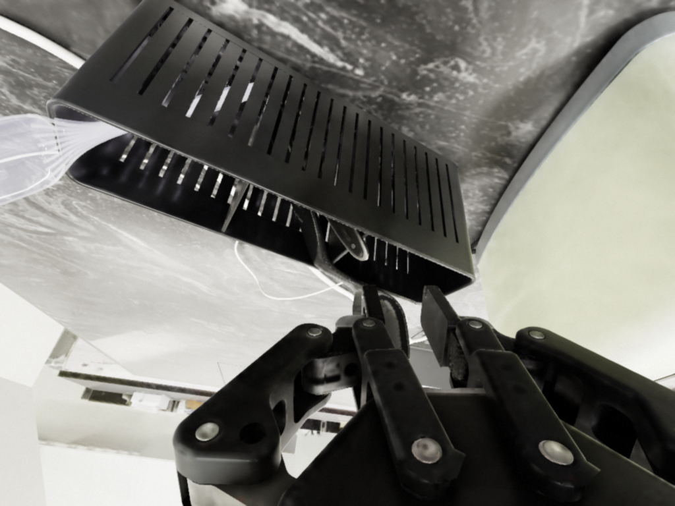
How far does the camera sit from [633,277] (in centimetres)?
17.2

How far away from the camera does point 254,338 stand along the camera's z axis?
2.604ft

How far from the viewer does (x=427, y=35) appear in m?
0.210

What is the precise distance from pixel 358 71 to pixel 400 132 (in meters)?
0.058

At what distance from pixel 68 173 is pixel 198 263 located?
0.327 metres

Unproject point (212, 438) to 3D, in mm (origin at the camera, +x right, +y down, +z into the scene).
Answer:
(-27, 41, 75)

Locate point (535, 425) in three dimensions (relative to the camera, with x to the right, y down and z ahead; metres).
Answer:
(0.043, 0.037, 0.074)

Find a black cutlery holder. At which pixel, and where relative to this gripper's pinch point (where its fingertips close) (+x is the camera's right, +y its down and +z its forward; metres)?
(104, 87), offset (-0.136, -0.101, -0.014)

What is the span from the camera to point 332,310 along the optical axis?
1.968 feet

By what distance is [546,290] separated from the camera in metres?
0.239

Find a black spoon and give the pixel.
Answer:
(308,227)

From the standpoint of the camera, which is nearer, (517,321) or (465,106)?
(465,106)

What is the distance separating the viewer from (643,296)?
166 millimetres

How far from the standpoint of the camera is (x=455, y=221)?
0.251 metres

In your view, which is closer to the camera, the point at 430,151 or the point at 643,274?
the point at 643,274

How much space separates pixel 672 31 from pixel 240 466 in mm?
264

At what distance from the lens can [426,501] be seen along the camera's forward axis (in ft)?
0.210

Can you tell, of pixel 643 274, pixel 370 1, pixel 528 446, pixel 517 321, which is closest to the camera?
pixel 528 446

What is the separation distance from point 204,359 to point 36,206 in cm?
71.8
